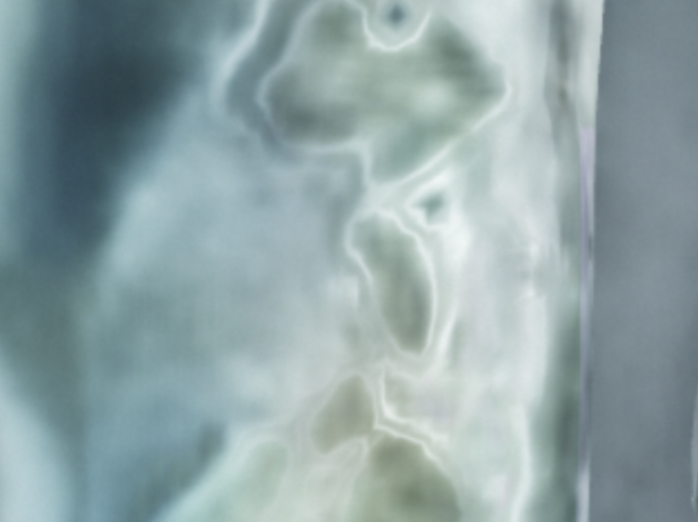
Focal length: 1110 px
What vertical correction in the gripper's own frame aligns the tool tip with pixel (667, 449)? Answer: Down 2.2 cm
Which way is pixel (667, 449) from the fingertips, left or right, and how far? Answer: Right 5.4 cm
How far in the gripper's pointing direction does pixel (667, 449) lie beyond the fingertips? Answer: 0.7 cm
